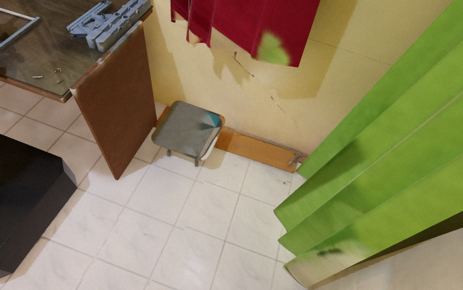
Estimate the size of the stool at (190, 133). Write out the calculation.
Real span ≈ 38.0 cm
Edges: (161, 120), (214, 145)
Span in the image = √((214 − 161)² + (145 − 120)²) = 59 px
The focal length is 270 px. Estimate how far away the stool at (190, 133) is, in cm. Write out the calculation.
Distance = focal length × real span ÷ span in the image = 270 × 38.0 ÷ 59 = 173.9 cm
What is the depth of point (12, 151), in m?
1.410
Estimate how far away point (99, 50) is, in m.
1.161
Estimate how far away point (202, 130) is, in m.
1.720
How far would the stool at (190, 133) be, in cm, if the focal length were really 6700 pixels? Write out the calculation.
Distance = focal length × real span ÷ span in the image = 6700 × 38.0 ÷ 59 = 4315.3 cm
